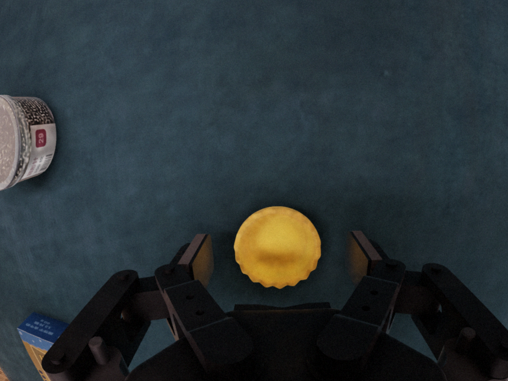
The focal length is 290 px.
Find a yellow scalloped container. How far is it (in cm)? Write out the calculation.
Position in the image: (266, 255)
Endpoints: (250, 279), (305, 215)
Apparent size = √((305 - 250)² + (279 - 215)²) = 84 px
Physical size ≈ 4.8 cm
Distance from the camera = focal length · physical size / apparent size = 290 · 4.8 / 84 = 16.6 cm
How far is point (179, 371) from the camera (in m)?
0.061
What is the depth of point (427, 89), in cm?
14.3
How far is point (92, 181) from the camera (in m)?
0.159
